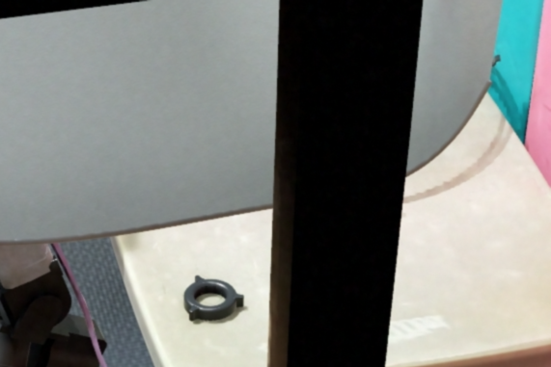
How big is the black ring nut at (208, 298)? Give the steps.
Physical span ≈ 6.1 cm
Edges: (183, 298), (243, 298)
Apparent span = 243 − 183 = 60 px
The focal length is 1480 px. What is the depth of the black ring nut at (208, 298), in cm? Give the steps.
Distance from the camera = focal length × physical span ÷ apparent span = 1480 × 6.1 ÷ 60 = 150.5 cm
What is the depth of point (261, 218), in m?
1.628
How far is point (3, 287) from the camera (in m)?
1.380
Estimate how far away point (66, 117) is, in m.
0.805
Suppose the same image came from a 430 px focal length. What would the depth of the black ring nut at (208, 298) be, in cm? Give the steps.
Distance from the camera = focal length × physical span ÷ apparent span = 430 × 6.1 ÷ 60 = 43.7 cm
